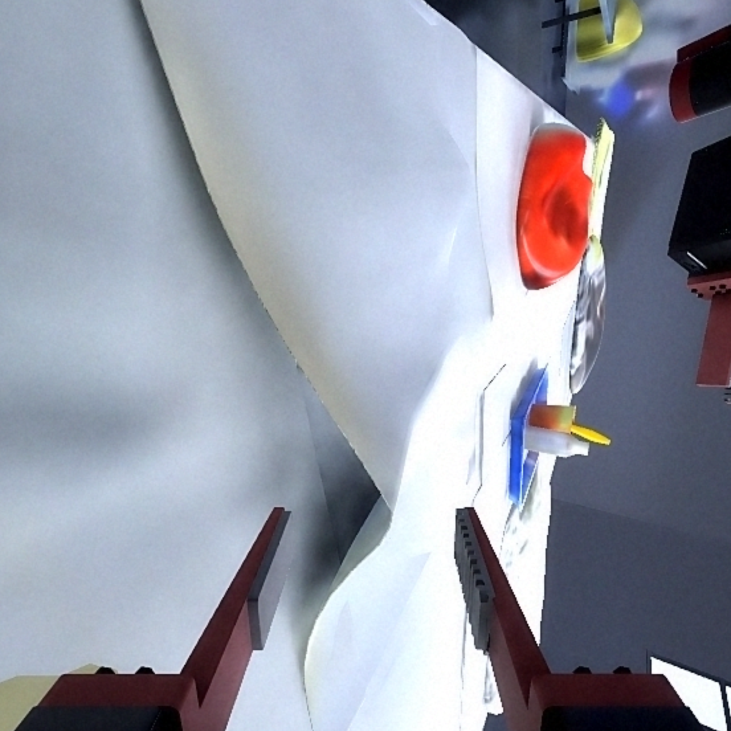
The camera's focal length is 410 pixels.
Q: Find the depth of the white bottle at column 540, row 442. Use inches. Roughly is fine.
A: about 30 inches
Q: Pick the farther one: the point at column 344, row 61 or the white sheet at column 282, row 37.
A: the point at column 344, row 61
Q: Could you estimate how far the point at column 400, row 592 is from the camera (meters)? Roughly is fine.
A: about 0.36 meters
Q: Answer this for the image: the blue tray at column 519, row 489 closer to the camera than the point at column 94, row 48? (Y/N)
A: N
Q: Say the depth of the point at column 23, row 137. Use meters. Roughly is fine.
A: about 0.11 meters
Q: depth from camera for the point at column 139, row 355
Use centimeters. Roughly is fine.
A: about 14 centimeters
